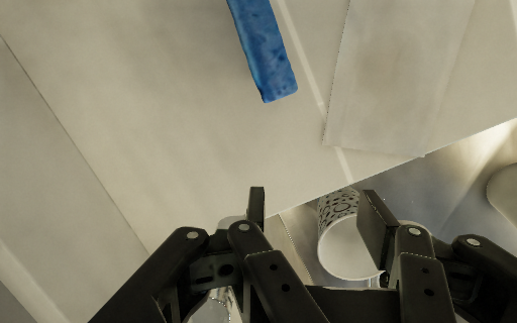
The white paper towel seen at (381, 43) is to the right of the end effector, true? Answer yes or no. yes
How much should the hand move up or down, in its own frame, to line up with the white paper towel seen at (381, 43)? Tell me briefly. Shift 7.8 centimeters up.
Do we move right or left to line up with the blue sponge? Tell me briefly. Confirmed: left.
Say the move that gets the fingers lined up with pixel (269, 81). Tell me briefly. Approximately 2.1 centimeters to the left and 5.9 centimeters up.
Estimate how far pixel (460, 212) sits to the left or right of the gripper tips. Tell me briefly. About 25.8 centimeters to the right, I think.
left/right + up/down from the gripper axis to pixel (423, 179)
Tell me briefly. You'd move 19.5 centimeters to the right and 9.7 centimeters down.
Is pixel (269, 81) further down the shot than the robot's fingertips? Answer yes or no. No.
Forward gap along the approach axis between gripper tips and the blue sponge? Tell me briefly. 1.7 centimeters ahead.
